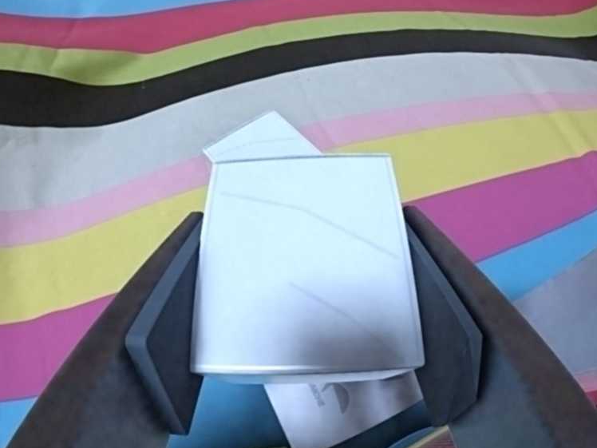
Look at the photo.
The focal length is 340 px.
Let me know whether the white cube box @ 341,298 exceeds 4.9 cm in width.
No

